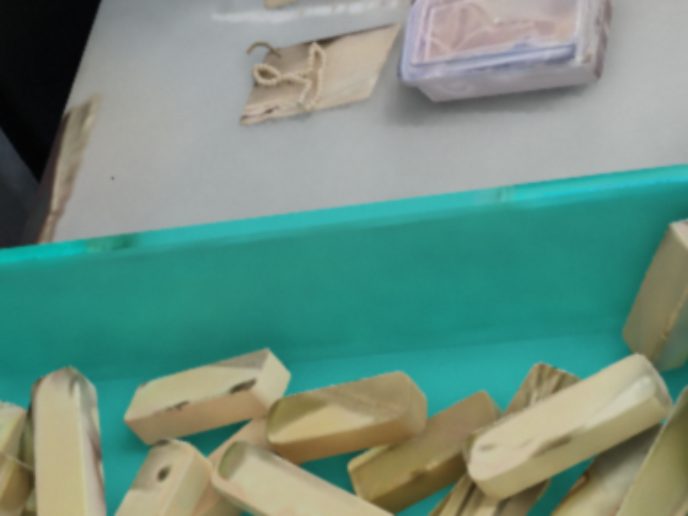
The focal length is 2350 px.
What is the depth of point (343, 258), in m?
1.12
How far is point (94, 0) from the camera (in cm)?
153.3
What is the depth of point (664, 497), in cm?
100.5
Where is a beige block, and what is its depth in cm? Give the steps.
Pixel: (66, 428)
Endpoints: (35, 481), (102, 477)
Size in pixels = √((102 - 35)² + (481 - 477)²) = 67 px
Actual size ≈ 3.2 cm
Distance = focal length × actual size / size in pixels = 2350 × 3.2 / 67 = 112.2 cm
